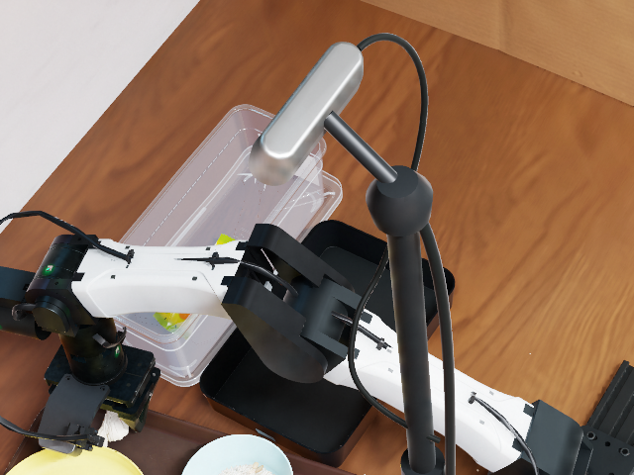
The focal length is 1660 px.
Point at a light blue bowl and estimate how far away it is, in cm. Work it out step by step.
Pixel: (249, 453)
Opposite edges: (194, 454), (285, 454)
Span in the image = 285 − 194 = 91 px
Real span ≈ 9.6 cm
Depth = focal length × real span / span in the image = 1660 × 9.6 / 91 = 175.1 cm
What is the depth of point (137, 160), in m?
2.052
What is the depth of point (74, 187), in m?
2.038
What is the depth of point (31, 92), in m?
1.954
